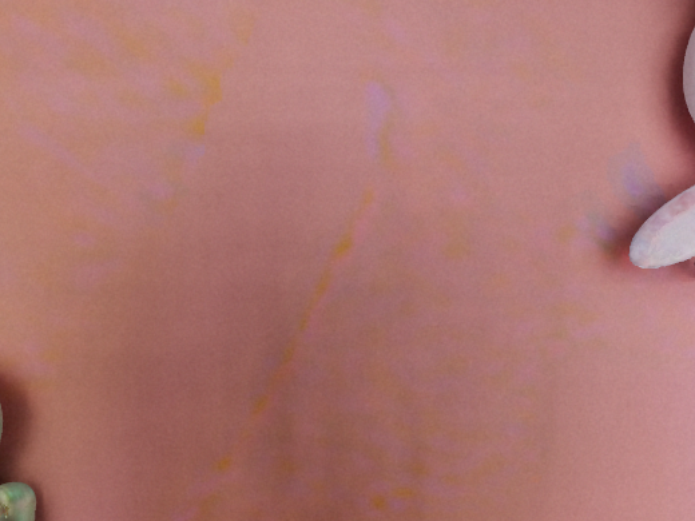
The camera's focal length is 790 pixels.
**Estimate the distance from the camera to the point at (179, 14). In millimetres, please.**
~165 mm

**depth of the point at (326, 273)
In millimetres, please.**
~179 mm

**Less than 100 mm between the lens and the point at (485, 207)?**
no

